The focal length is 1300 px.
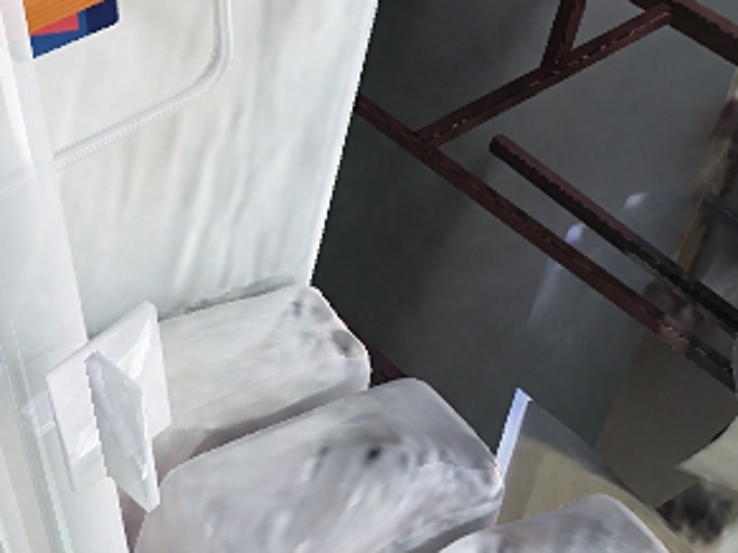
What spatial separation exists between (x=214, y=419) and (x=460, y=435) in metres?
0.068

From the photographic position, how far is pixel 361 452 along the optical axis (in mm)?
343

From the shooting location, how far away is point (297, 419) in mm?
354

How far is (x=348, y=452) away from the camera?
34.2 cm

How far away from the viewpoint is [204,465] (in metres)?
0.327

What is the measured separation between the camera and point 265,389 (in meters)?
0.358

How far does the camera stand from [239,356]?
36.3 centimetres

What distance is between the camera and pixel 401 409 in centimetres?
36.5

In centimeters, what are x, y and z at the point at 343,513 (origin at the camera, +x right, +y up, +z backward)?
(-0.7, -5.8, -32.7)

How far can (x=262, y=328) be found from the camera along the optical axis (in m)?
0.376

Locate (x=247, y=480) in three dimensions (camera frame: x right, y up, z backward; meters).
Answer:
(-0.030, -0.050, -0.325)

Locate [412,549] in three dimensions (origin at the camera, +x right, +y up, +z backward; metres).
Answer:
(0.011, -0.071, -0.348)

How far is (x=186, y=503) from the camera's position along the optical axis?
1.040 feet
